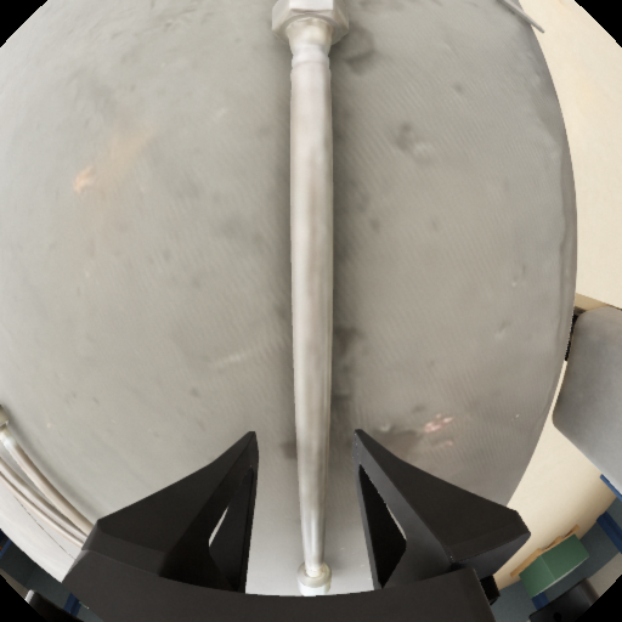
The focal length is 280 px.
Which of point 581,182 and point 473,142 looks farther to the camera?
point 581,182

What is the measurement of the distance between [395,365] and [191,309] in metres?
0.087

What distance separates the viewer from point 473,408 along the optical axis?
0.123 meters

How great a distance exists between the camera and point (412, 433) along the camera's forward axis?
0.411 feet

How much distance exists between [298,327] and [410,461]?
0.105 meters

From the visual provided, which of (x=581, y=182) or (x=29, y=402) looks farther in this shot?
(x=581, y=182)

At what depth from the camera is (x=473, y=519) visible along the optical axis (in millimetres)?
37

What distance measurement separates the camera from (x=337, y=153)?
9.0cm

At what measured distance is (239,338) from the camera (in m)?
0.108

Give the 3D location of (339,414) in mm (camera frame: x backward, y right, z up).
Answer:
(-120, 13, -47)

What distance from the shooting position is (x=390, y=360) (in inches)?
4.46

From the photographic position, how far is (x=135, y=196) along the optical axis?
0.091m

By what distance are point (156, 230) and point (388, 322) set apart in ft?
0.325

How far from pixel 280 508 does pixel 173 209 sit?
0.550 feet

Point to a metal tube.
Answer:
[307, 102]

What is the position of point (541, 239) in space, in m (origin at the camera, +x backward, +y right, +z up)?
(-0.100, 0.111, 0.034)

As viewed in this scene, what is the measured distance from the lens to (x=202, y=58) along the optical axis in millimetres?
76

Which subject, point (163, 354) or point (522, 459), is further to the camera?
point (522, 459)
